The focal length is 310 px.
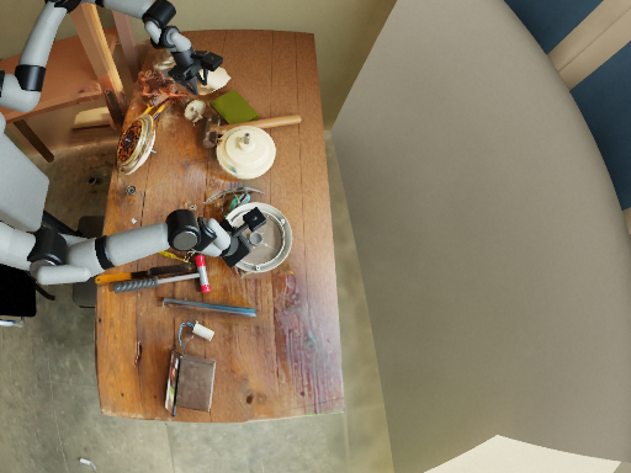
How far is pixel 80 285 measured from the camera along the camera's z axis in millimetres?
1194

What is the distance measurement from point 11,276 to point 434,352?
2.367m

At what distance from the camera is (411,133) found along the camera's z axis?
7.273 ft

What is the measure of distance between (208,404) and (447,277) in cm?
174.0

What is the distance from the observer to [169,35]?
53.2cm

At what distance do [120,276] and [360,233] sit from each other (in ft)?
4.598

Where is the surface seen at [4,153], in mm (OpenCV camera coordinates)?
(-721, -193, 428)

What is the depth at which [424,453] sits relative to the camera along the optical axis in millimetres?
1545

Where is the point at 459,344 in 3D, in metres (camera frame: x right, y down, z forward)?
(0.962, 0.723, 1.815)

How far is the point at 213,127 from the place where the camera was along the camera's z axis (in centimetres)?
88.4

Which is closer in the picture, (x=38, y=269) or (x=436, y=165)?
(x=38, y=269)

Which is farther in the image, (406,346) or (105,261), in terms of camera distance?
(406,346)

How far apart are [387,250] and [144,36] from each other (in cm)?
177.4

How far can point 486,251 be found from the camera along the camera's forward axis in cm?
208.2

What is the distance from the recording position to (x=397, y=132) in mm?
2183

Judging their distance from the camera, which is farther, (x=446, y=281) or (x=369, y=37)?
(x=446, y=281)

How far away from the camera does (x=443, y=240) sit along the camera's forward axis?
6.574 ft
